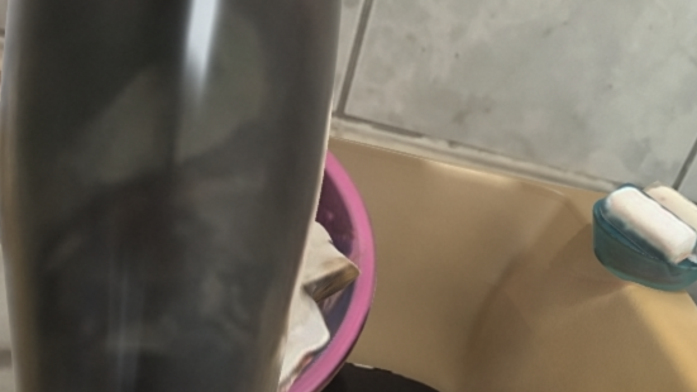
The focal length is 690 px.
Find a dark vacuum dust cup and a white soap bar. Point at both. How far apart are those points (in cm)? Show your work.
Dark vacuum dust cup: pixel (204, 13), depth ≈ 17.4 cm
White soap bar: pixel (659, 228), depth ≈ 47.9 cm
Difference across the image ≈ 23.5 cm
Depth difference = 47.9 - 17.4 = 30.5 cm
Total distance = sqrt(difference across the image^2 + depth difference^2) = sqrt(23.5^2 + 30.5^2) = 38.5 cm
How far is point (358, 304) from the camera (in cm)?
37.6
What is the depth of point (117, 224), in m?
0.158
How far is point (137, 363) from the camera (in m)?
0.154
